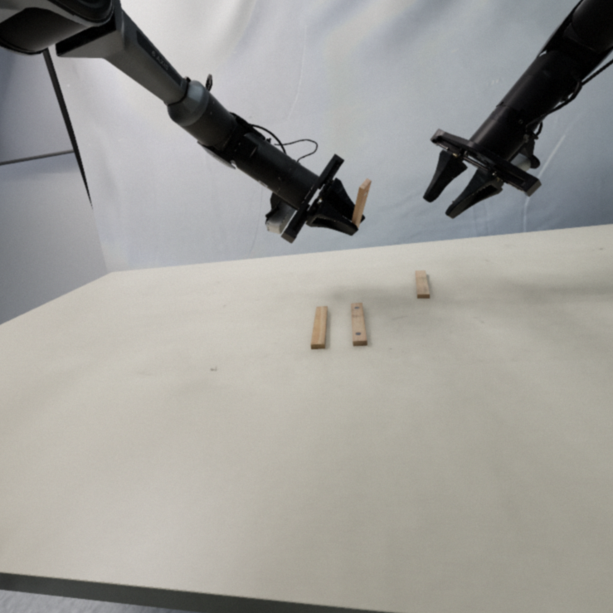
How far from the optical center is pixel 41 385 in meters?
0.40

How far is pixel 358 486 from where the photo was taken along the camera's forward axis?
0.786ft

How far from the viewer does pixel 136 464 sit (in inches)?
10.94

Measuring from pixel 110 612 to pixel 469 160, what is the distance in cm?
125.8

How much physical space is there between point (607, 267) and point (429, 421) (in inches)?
18.33

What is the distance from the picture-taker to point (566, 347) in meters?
0.35

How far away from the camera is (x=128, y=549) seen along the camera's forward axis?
8.66 inches

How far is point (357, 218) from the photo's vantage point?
1.449 ft

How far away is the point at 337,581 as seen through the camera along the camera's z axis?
0.636 ft

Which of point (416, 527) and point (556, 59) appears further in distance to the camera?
point (556, 59)

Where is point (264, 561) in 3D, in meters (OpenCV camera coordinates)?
(-0.026, 0.143, 0.206)

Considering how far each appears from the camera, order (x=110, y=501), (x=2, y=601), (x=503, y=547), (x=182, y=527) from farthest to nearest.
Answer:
(x=2, y=601) > (x=110, y=501) > (x=182, y=527) > (x=503, y=547)

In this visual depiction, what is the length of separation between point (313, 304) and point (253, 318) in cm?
9.9

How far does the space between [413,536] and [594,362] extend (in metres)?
0.25

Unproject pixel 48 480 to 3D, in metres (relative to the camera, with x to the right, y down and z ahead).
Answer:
(-0.212, 0.137, 0.273)

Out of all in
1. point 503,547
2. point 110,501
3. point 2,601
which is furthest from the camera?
point 2,601

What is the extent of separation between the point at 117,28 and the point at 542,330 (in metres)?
0.52

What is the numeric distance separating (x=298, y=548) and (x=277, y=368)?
18.2cm

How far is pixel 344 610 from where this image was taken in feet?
0.61

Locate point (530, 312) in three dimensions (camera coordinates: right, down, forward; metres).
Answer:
(0.284, -0.001, 0.417)

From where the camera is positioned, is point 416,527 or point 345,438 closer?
point 416,527

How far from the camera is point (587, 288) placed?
45.6 cm

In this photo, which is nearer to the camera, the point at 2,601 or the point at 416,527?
the point at 416,527
